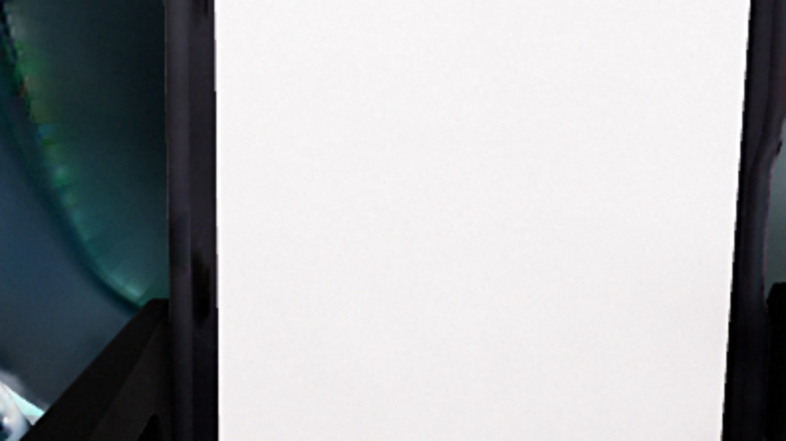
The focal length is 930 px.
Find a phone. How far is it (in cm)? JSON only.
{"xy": [479, 54], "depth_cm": 11.8}
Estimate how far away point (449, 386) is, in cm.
12.4
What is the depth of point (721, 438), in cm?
12.5
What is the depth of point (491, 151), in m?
0.119
